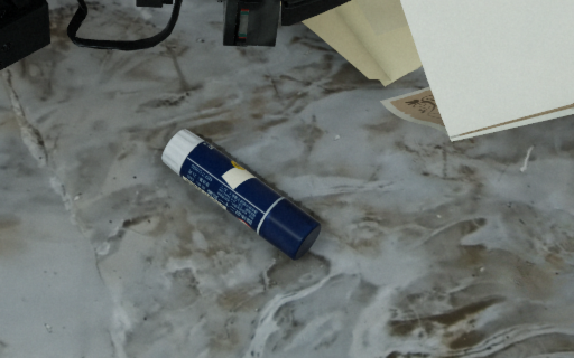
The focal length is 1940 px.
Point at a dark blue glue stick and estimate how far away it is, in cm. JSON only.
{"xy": [200, 167], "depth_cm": 108.6}
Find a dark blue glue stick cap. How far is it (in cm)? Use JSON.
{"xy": [293, 223], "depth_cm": 107.0}
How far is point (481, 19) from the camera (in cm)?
97.0
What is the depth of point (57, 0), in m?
1.162
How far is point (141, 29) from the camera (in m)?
1.154
